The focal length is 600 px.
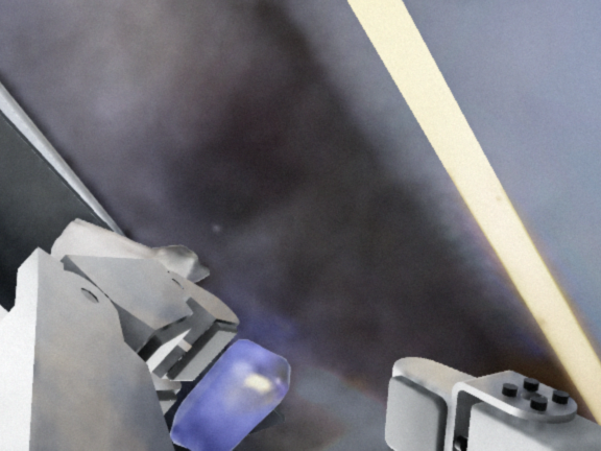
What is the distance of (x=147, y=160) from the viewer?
1.438 meters

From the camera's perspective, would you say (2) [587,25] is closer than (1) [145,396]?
No

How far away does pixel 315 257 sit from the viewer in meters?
1.575

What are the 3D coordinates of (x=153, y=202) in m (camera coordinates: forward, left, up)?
(1.503, 0.373, 0.060)

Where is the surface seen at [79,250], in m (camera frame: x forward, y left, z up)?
(1.291, 0.485, -0.054)

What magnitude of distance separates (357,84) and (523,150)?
41.5 centimetres

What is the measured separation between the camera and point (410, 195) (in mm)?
1459

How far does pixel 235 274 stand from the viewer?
5.311 ft

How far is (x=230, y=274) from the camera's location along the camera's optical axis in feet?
5.314

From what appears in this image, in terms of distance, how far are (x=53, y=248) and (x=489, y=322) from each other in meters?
1.153

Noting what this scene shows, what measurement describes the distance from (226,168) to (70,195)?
0.366 m

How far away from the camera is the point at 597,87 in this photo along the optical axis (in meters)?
1.293

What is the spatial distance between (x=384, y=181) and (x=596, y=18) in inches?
21.51

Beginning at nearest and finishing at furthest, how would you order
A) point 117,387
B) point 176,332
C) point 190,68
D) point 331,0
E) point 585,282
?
point 117,387, point 176,332, point 331,0, point 190,68, point 585,282

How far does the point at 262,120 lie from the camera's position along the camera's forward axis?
4.487 ft

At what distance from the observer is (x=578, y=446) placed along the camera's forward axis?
0.134 m

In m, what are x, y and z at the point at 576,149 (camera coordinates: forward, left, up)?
(1.374, -0.625, 0.172)

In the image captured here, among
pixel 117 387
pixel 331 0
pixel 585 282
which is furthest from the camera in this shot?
pixel 585 282

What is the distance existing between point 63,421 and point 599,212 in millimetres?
1585

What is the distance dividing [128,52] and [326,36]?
0.432 m

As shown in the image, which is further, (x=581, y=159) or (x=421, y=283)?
(x=421, y=283)

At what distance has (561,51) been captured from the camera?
1255 mm

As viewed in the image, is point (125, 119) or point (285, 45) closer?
point (285, 45)
